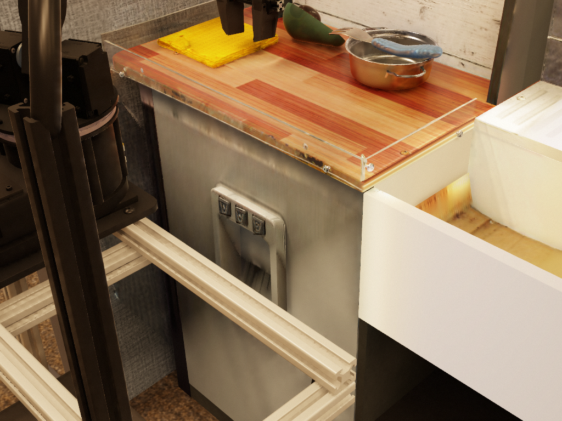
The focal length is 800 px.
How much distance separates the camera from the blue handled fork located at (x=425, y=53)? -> ~795 millimeters.
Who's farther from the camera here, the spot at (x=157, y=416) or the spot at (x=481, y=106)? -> The spot at (x=157, y=416).
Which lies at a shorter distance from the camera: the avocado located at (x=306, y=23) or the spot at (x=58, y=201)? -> The spot at (x=58, y=201).
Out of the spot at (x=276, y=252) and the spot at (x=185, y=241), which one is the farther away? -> The spot at (x=185, y=241).
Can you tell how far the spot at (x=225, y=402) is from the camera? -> ~1092 millimeters.
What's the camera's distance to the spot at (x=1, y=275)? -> ~567 millimeters.
